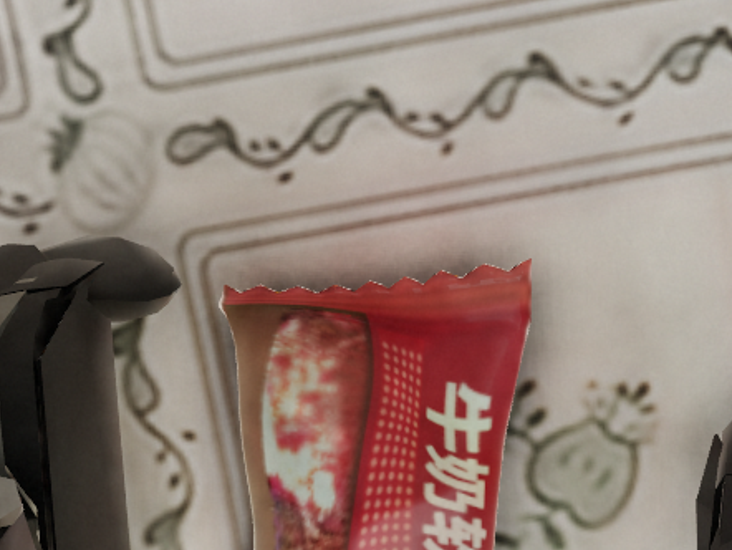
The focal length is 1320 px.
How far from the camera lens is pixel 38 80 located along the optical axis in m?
0.148

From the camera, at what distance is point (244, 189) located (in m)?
0.150

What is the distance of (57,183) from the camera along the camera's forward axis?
150 mm

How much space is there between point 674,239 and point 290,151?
1.77 inches

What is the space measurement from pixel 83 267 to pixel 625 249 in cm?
6.7

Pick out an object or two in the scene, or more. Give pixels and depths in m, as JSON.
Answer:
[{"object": "red milk candy", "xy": [350, 449], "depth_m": 0.139}]

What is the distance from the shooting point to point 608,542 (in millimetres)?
155

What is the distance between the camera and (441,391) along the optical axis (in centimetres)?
13.8

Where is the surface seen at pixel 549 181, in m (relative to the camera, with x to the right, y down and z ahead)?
(0.021, -0.011, 0.149)

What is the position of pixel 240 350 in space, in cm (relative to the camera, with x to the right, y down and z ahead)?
(-1.4, 0.8, 14.3)

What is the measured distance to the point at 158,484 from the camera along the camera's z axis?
0.155m

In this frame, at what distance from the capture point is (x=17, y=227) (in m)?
0.151

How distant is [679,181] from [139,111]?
6.2 centimetres

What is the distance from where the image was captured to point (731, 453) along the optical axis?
0.404 feet

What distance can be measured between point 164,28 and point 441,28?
0.031 m
